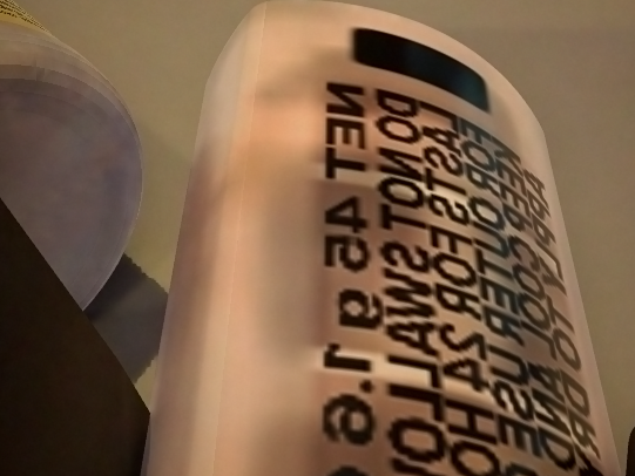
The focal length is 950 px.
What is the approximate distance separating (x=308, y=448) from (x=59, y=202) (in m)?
0.069

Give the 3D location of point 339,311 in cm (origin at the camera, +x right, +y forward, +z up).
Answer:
(0.2, 8.1, -0.6)

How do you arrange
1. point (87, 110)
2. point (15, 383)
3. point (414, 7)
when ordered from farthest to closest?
point (414, 7), point (87, 110), point (15, 383)

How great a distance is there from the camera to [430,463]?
0.073 m

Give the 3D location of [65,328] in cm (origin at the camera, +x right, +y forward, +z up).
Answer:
(-1.7, 6.4, -0.6)

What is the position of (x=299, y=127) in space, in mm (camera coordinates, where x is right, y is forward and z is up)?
(-2, 96, 11)

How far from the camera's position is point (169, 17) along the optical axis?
197 millimetres

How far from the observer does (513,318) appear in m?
0.089

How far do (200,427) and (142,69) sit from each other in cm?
12.5

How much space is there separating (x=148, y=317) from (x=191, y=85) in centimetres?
5.4

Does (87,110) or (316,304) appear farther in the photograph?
(87,110)

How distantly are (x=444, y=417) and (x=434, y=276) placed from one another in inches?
0.59

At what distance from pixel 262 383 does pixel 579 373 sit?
3.5 cm

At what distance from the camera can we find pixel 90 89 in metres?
0.120

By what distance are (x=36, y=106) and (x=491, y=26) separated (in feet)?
0.344

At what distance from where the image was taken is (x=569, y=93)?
177 mm

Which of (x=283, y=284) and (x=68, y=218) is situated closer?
(x=283, y=284)

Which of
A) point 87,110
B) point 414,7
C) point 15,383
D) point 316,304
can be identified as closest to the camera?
point 15,383

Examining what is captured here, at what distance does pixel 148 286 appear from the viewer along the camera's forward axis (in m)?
0.152

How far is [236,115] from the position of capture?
9.9 centimetres

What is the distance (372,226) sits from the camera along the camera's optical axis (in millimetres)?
89

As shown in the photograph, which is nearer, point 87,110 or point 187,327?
point 187,327

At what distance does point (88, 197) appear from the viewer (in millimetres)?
132
